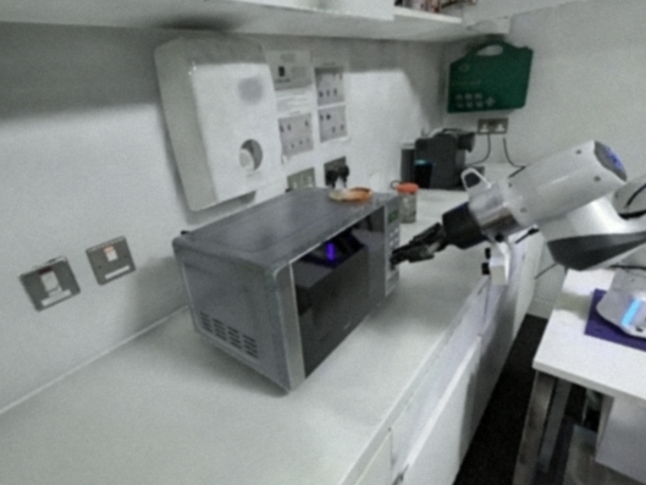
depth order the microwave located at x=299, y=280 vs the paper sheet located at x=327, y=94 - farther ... paper sheet
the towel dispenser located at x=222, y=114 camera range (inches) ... 27.8
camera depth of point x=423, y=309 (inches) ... 32.2
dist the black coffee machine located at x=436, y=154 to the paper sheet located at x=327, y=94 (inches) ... 26.1
